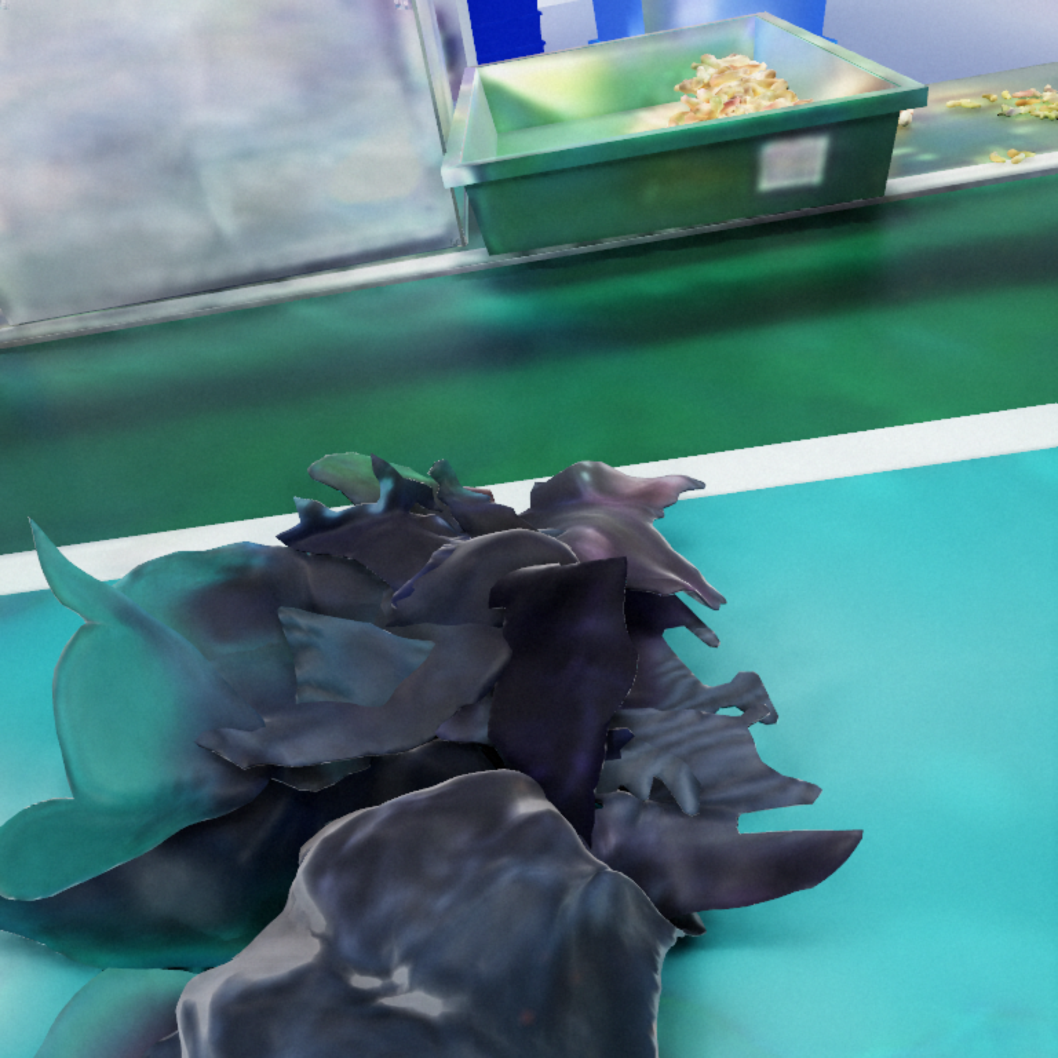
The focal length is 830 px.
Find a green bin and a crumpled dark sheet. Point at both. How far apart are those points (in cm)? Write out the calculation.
Green bin: at (513, 145), depth ≈ 116.0 cm
Crumpled dark sheet: at (683, 854), depth ≈ 27.0 cm
Offset across the image ≈ 64.8 cm
Depth offset = 116.0 − 27.0 = 89.0 cm
Distance = √(offset across the image² + depth offset²) = √(64.8² + 89.0²) = 110.1 cm
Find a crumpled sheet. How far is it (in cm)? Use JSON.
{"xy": [135, 718], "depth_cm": 29.9}
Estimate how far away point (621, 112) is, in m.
1.209
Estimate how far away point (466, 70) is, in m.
1.184
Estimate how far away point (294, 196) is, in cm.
82.8
